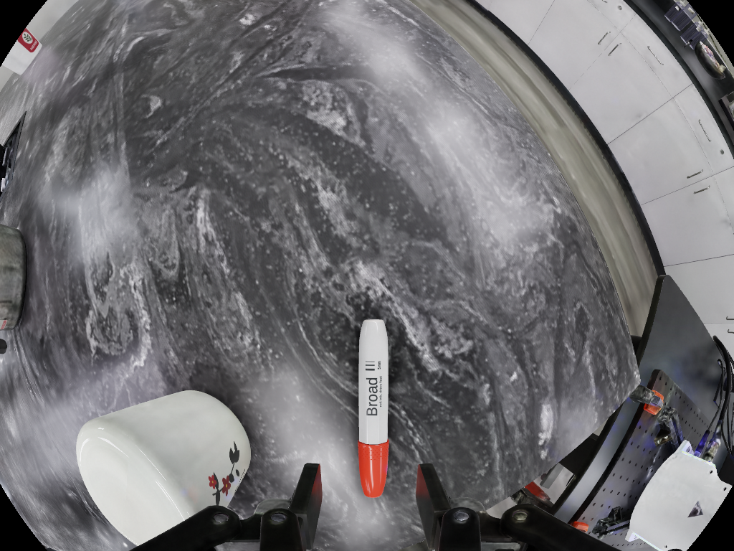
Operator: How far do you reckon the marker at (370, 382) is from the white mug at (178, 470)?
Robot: 13.0 centimetres
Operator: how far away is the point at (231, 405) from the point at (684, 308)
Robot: 64.0 centimetres
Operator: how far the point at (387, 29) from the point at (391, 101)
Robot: 11.0 centimetres
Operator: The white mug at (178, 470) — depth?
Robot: 10.1 centimetres
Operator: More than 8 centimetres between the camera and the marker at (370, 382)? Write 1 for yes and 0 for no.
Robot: 1
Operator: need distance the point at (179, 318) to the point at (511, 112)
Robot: 34.4 centimetres
